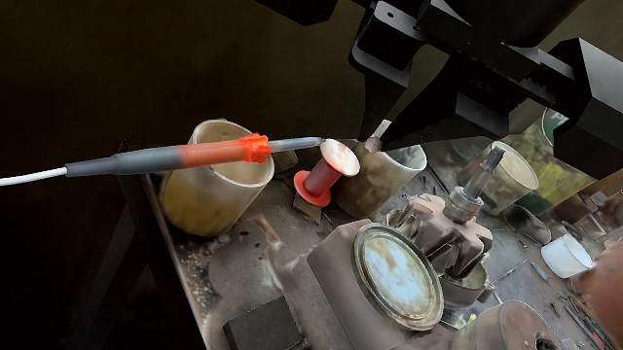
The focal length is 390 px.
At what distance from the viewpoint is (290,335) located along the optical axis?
1.079 ft

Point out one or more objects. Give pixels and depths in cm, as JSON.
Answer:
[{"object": "orange handled soldering iron", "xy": [245, 148], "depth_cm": 33.2}, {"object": "alternator rotor", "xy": [449, 224], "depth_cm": 41.8}, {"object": "white plastic cup", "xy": [564, 256], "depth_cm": 70.6}, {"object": "shallow round tin", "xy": [373, 254], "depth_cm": 30.8}, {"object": "red spool", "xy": [348, 166], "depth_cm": 45.3}]

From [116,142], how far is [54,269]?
0.35 m

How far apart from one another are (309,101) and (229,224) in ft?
1.04

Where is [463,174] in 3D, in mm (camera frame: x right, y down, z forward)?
(290, -1, 745)

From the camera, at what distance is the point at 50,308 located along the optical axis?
816mm

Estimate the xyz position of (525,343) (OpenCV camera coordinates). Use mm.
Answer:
(132, 104, 241)

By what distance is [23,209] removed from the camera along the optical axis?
54.5 centimetres

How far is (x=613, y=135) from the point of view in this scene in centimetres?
16.2

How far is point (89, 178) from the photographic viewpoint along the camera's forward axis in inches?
21.73

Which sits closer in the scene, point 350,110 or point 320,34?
point 320,34

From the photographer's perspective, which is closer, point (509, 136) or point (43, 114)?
point (43, 114)

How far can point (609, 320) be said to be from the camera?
65.0 cm

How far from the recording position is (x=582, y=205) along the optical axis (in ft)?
2.91

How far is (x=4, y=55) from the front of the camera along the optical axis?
1.208 feet

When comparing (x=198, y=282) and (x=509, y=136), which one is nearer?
(x=198, y=282)

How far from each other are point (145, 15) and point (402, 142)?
0.32m

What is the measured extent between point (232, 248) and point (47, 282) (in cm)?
55.3
